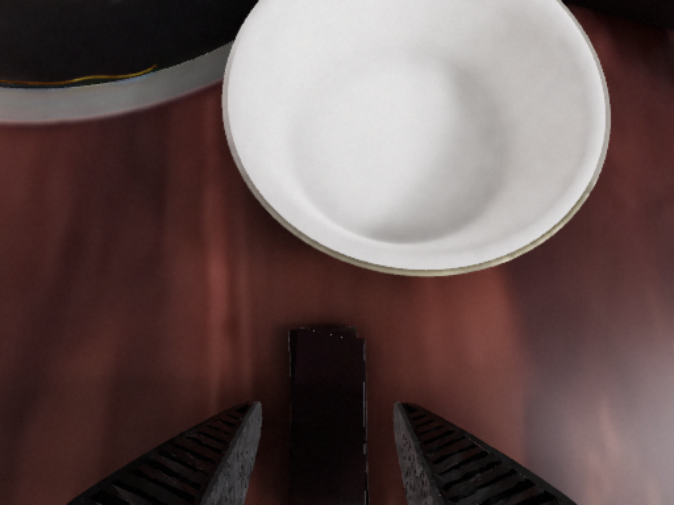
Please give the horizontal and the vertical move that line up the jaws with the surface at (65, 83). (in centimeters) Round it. 11 cm to the left and 10 cm up
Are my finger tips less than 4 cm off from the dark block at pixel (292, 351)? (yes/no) Yes
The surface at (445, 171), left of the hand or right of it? Right
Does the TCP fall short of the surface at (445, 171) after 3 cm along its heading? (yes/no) Yes
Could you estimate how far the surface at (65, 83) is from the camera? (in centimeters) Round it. 15 cm
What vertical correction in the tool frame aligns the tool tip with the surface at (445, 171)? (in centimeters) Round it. 7 cm up
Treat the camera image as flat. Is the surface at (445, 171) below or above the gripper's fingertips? Above
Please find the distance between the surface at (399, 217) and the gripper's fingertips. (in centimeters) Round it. 7 cm
